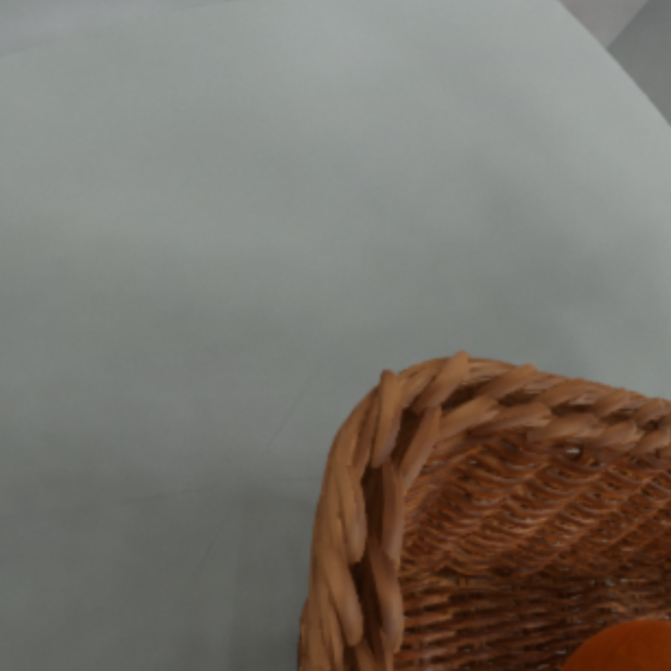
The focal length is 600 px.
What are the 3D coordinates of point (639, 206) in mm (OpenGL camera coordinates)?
(243, 104, -429)

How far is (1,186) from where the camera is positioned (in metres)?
0.23

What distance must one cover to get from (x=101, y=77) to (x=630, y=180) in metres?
0.40

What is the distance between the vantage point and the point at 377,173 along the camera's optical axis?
1.032 ft

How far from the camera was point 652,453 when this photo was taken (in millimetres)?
127

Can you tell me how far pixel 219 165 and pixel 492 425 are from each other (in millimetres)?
212

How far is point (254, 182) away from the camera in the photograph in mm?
279

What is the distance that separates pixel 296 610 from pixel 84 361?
0.405ft

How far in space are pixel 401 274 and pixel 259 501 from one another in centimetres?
13.3

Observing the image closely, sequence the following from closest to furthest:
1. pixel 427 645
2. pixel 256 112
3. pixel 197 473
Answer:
pixel 427 645, pixel 197 473, pixel 256 112

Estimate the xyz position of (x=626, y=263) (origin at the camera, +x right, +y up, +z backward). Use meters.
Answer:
(0.204, 0.053, -0.385)

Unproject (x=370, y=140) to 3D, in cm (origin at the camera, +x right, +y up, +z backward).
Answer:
(2.2, 10.9, -32.4)

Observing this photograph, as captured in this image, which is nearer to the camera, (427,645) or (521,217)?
(427,645)

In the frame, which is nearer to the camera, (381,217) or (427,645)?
(427,645)

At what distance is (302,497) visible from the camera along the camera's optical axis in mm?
224

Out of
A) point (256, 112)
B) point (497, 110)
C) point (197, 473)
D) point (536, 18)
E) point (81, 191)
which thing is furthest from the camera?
point (536, 18)

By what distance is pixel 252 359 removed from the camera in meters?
0.24

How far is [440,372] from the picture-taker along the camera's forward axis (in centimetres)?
10.5

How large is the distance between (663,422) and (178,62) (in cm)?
28.7

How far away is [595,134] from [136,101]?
0.36m

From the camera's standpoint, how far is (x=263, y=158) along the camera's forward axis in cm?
28.7

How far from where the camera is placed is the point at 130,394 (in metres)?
0.21

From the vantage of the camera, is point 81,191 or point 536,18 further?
point 536,18
